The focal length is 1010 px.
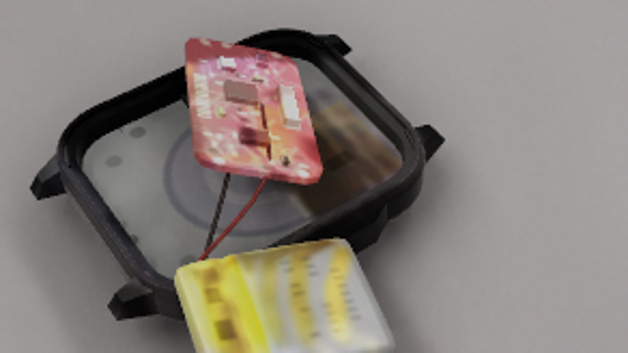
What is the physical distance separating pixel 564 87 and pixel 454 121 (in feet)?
0.062

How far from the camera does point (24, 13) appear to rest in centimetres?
17.3

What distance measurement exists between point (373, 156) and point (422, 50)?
30 mm

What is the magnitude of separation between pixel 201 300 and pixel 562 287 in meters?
0.048

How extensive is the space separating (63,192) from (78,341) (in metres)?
0.021

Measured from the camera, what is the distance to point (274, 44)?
5.99 inches

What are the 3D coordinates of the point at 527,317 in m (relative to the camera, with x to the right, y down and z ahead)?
(0.027, 0.018, 0.128)

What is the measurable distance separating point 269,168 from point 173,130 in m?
0.025

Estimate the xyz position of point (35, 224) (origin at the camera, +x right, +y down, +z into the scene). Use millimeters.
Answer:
(-37, 7, 144)

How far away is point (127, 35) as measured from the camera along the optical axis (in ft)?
0.552

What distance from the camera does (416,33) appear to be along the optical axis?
16.5cm

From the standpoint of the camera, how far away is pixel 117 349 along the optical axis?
0.130 meters

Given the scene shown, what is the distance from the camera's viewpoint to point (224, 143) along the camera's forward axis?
0.417 ft

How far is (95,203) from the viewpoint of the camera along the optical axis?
0.440 feet

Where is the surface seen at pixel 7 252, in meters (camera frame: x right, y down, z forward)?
(-0.040, 0.010, 0.141)

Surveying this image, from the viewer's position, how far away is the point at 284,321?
4.41 inches

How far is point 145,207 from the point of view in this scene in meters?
0.137
